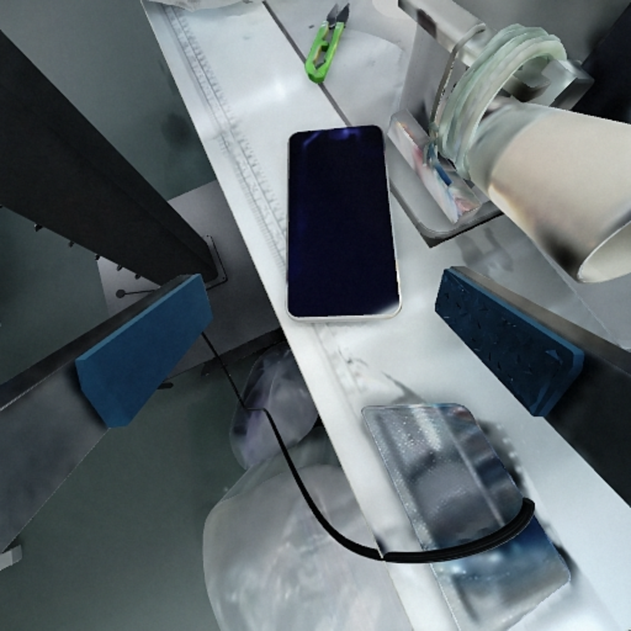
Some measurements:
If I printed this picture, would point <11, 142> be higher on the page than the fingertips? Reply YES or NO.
YES.
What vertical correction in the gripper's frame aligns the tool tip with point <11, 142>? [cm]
Up: 8.3 cm.
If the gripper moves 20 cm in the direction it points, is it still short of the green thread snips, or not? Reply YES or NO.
YES.
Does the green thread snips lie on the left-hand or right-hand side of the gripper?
Right.
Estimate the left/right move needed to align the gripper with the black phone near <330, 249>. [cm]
Right: 0.8 cm.
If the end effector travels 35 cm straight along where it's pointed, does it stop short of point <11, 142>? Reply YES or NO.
NO.
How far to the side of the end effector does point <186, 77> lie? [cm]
Left: 13.3 cm.
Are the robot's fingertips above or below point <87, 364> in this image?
Above.
